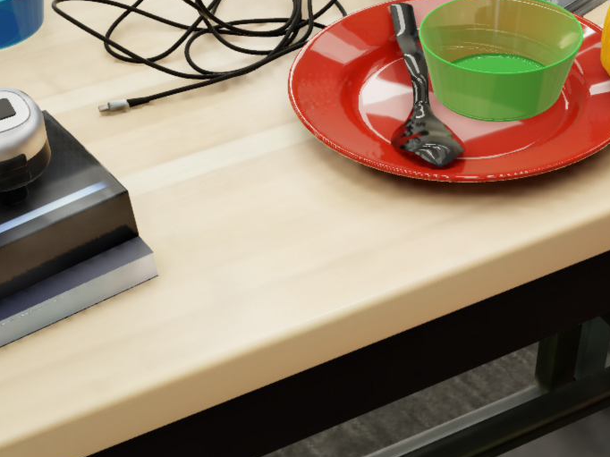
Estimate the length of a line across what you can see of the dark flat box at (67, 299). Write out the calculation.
Physical size ~ 2.6 cm
Opposite edges: (56, 274), (74, 313)
Size in the image = sqrt((74 - 56)**2 + (313 - 274)**2) = 43 px
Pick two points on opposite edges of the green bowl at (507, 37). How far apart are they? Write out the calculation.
Physical size ~ 10.6 cm
Opposite edges: (424, 57), (574, 57)
Size in the image = 574 - 424 = 150 px
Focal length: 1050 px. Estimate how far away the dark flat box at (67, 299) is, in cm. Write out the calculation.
Distance = focal length * physical size / size in the image = 1050 * 2.6 / 43 = 63.5 cm
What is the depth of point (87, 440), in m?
0.610
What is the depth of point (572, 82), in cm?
79.8
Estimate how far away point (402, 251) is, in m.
0.681
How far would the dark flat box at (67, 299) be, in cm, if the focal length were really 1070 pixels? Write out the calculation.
Distance = focal length * physical size / size in the image = 1070 * 2.6 / 43 = 64.7 cm
